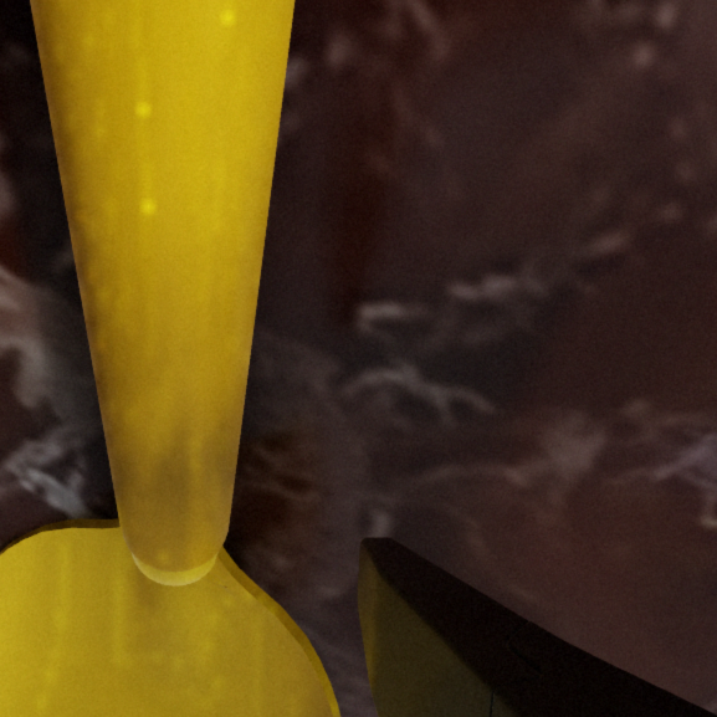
side offset from the jaws to point (512, 599) - Right by 5.6 cm
remaining stroke from the fingertips to point (512, 599) - 3.6 cm
